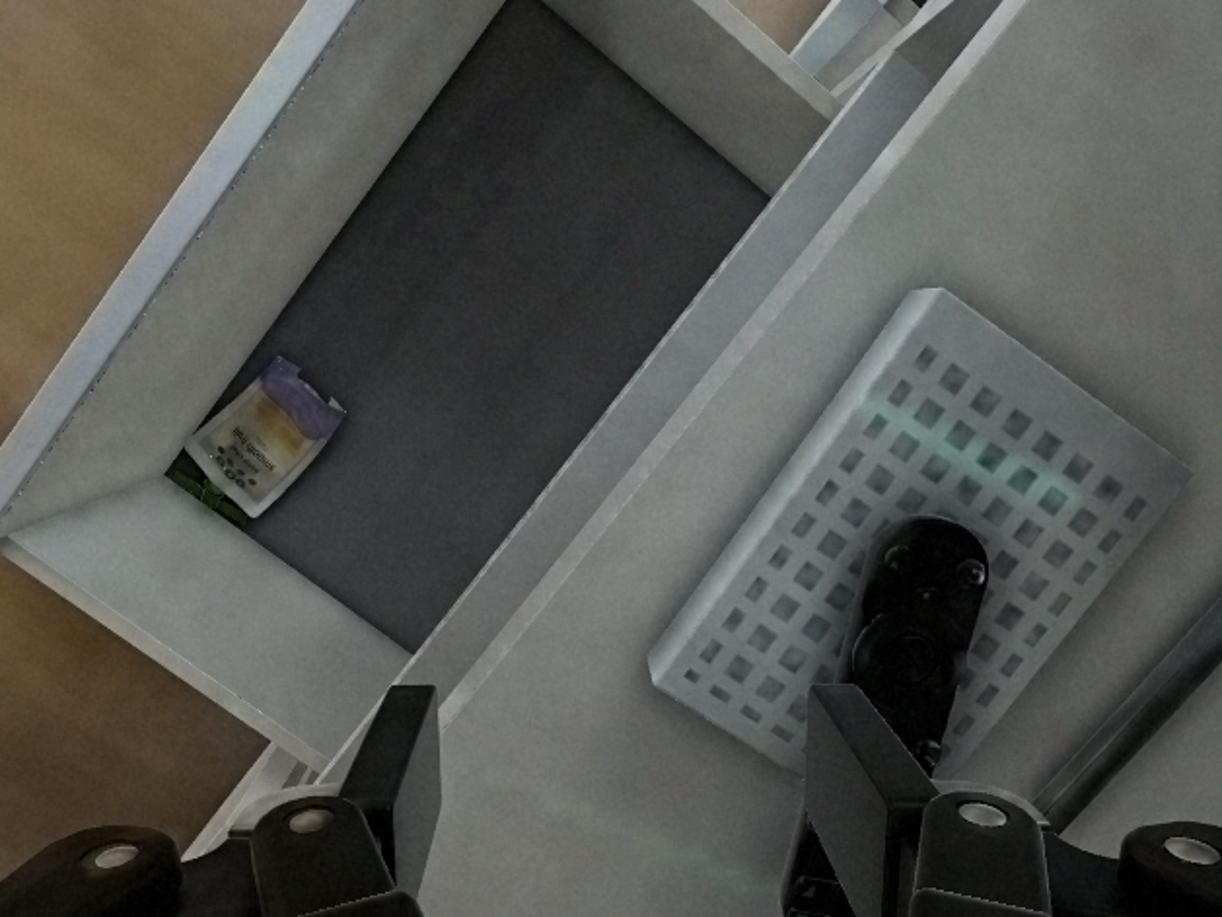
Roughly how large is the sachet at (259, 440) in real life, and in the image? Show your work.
Real span ≈ 12.8 cm
Opposite edges: (200, 500), (311, 389)
Span in pixels = sqrt((311 - 200)^2 + (500 - 389)^2) = 157 px
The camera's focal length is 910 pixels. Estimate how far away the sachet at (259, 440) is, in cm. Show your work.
Depth = focal length * real span / span in pixels = 910 * 12.8 / 157 = 74.2 cm
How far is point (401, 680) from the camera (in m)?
0.482
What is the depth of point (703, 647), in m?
0.247
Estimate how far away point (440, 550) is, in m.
0.745
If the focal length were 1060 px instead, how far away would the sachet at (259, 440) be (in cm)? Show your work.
Depth = focal length * real span / span in pixels = 1060 * 12.8 / 157 = 86.4 cm
